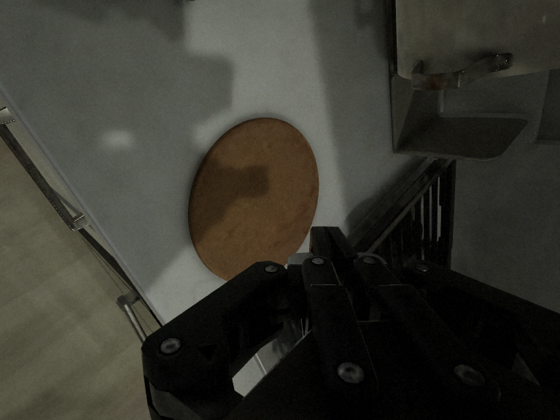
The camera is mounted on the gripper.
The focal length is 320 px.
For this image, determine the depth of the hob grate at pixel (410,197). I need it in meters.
About 0.539 m.
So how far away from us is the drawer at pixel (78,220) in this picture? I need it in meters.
About 0.366 m.
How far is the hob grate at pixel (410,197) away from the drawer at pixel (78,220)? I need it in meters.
About 0.485 m.
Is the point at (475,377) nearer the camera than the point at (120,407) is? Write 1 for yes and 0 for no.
1
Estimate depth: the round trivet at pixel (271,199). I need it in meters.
About 0.358 m.
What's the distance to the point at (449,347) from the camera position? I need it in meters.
About 0.079 m.
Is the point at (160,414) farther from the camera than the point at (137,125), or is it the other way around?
The point at (137,125).
